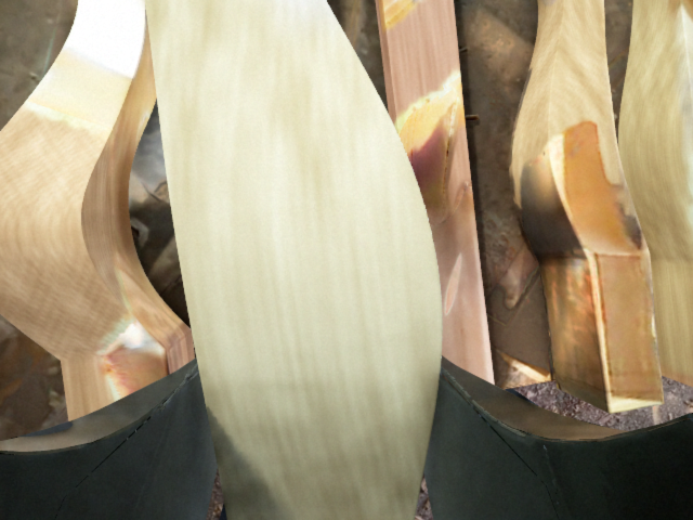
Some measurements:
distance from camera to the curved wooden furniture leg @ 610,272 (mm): 268
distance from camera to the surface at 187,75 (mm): 102
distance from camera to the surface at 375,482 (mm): 115
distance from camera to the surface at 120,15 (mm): 247
